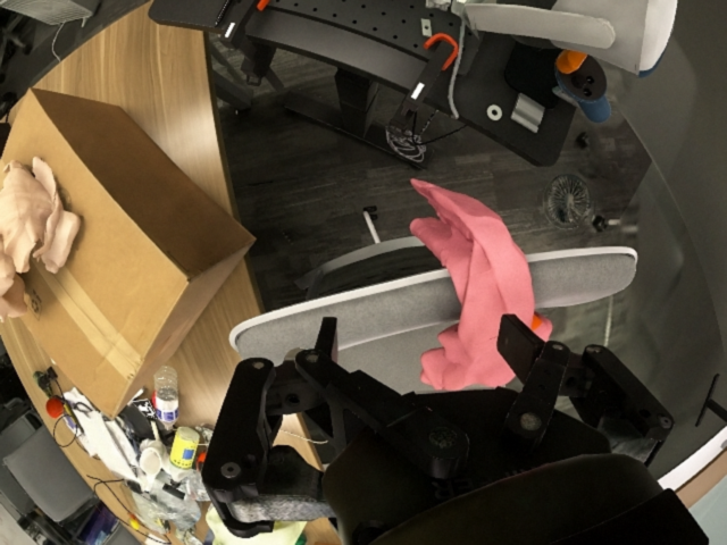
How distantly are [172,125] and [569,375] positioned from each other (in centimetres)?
70.0

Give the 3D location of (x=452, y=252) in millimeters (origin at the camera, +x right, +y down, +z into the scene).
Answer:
(74, -16, 259)

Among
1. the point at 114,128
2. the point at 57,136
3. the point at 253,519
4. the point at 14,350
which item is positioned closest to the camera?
the point at 253,519

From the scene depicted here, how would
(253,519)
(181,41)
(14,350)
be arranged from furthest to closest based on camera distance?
(14,350) > (181,41) > (253,519)

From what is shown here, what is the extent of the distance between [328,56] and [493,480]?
392 millimetres

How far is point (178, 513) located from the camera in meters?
0.731

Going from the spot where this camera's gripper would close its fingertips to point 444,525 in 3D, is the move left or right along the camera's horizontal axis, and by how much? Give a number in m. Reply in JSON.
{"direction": "left", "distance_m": 0.018}

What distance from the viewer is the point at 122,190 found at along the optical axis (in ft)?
1.071

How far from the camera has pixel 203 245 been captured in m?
0.406

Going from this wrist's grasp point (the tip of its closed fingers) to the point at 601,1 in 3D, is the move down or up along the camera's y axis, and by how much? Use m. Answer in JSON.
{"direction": "up", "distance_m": 0.206}

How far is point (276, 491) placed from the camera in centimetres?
6.2

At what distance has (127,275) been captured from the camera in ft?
1.066

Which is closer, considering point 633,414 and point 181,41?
point 633,414

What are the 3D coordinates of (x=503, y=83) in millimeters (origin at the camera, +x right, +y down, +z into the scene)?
(169, -228, 315)

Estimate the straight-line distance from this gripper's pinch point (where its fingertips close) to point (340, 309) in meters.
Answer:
0.097

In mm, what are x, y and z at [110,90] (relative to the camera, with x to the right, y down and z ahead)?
(-566, -408, 478)

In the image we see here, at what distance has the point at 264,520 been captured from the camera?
0.065 metres

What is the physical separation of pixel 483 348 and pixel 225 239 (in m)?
0.409

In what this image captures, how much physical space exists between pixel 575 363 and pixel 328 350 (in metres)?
0.102

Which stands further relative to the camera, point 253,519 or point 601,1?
point 601,1

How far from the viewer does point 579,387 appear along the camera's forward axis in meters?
0.107

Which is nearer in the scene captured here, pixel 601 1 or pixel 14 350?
pixel 601 1

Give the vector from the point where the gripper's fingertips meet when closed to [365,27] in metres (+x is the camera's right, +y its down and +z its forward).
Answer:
(-0.028, -0.302, 0.118)

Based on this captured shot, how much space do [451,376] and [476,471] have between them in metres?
0.244

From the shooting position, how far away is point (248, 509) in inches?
2.39

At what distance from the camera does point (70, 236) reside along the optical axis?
29.3cm

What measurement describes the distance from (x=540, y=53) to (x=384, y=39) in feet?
0.662
